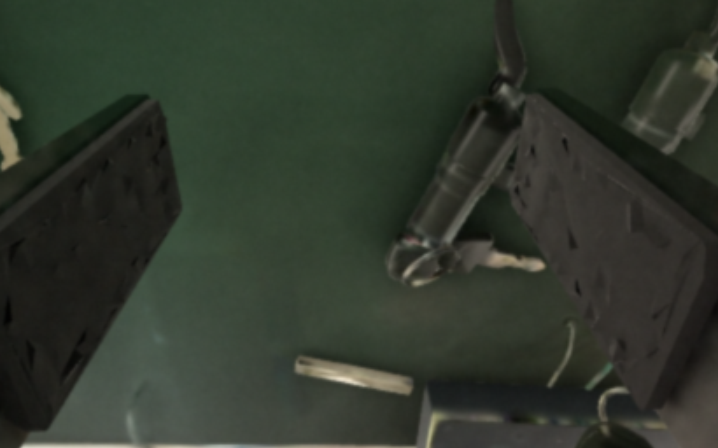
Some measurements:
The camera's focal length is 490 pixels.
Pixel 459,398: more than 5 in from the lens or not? yes
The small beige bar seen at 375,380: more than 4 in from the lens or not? yes
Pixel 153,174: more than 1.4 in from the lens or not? yes
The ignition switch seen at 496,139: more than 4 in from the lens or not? yes
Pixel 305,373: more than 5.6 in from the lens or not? yes
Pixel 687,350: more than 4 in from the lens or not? no
